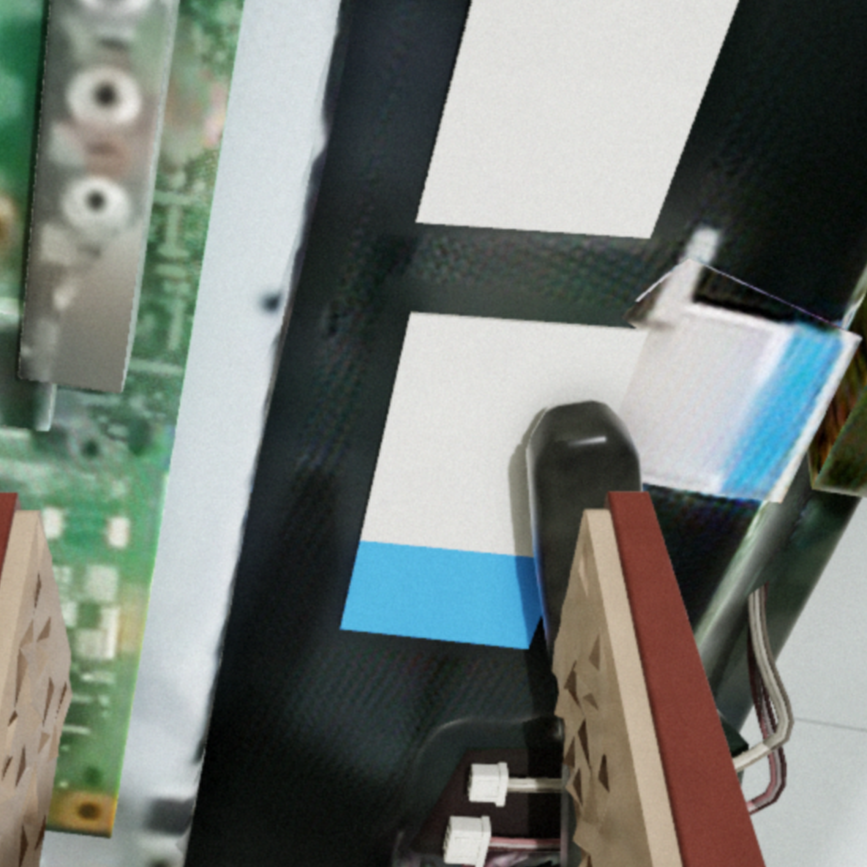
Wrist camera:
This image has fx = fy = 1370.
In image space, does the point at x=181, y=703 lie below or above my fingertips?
below
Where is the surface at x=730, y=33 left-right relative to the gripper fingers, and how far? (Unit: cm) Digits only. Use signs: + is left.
-5
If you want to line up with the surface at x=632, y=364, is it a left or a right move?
right
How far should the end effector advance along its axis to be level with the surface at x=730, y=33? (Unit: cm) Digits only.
8
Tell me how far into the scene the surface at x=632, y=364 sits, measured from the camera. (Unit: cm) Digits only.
20
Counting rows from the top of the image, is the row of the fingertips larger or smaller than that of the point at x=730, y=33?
larger
